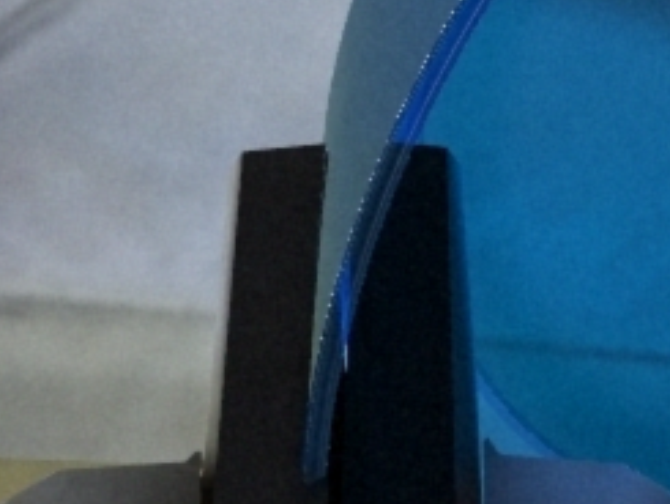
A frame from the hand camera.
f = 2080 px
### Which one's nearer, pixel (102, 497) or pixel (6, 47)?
pixel (102, 497)

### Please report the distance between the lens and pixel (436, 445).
around 114 millimeters

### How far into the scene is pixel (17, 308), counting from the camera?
around 222 millimeters

